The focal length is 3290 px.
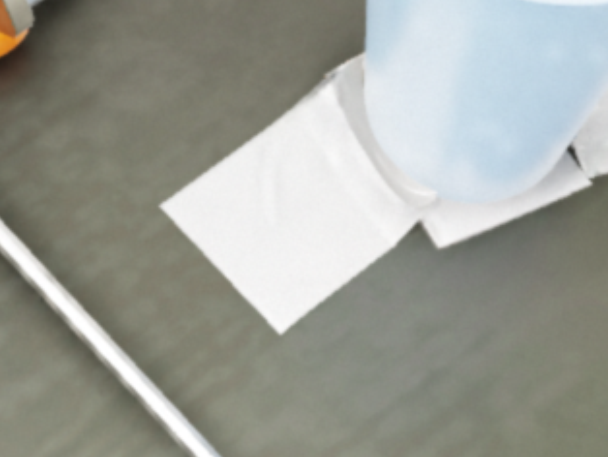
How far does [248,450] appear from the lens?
0.835 metres

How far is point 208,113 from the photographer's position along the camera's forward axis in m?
0.878

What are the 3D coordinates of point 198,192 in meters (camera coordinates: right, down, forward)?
(-0.028, -0.009, 0.867)

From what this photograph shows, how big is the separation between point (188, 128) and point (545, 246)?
100 millimetres

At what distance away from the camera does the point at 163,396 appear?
832 millimetres

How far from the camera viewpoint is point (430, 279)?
86.3 cm

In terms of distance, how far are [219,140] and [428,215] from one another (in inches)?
2.33

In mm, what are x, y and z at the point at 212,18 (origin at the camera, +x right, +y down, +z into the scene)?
(-25, -57, 892)

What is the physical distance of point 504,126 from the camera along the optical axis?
0.820 m

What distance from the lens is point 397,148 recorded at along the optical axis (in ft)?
2.813

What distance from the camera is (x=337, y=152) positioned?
2.874ft

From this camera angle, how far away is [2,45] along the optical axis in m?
0.869

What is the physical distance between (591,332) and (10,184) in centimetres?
15.7

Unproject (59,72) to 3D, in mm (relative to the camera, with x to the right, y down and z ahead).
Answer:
(-66, -42, 879)

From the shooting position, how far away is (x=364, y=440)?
84.0 cm
